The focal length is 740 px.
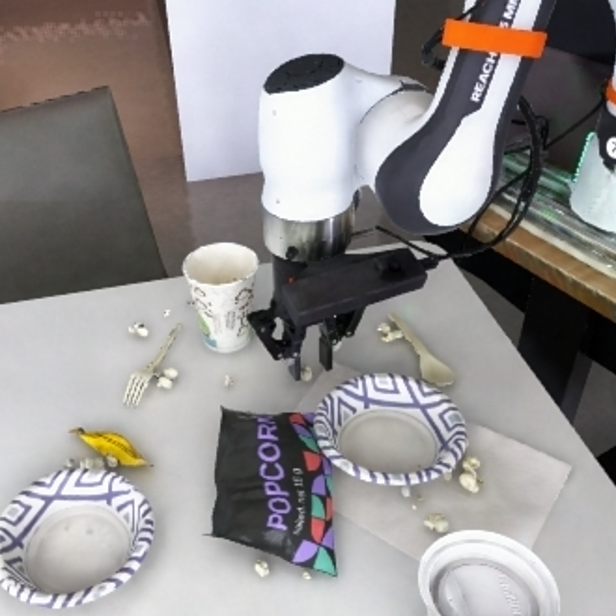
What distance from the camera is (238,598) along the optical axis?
65.7cm

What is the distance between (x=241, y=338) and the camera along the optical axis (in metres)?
0.907

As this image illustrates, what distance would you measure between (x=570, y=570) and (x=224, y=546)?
0.307m

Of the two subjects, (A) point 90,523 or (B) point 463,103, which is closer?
(B) point 463,103

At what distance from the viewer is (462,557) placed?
0.579m

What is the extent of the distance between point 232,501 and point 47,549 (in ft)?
0.612

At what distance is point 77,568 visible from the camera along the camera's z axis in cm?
67.4

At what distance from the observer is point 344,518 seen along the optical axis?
726mm

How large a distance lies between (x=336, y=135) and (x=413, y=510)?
36.2 cm

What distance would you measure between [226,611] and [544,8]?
1.801 feet

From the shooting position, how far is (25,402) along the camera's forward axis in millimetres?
844

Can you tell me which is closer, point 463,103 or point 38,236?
point 463,103

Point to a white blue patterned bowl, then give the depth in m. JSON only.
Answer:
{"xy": [40, 553], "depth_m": 0.685}

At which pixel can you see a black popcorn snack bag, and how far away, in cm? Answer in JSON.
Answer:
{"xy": [290, 497], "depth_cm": 69.2}

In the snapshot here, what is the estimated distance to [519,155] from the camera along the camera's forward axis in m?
1.201

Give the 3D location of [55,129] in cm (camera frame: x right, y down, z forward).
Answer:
(-48.4, -34.0, 136.2)

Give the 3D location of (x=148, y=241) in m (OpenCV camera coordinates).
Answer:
(-0.338, -0.139, 1.525)

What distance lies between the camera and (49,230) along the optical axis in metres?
1.424

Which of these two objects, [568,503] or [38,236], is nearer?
[568,503]
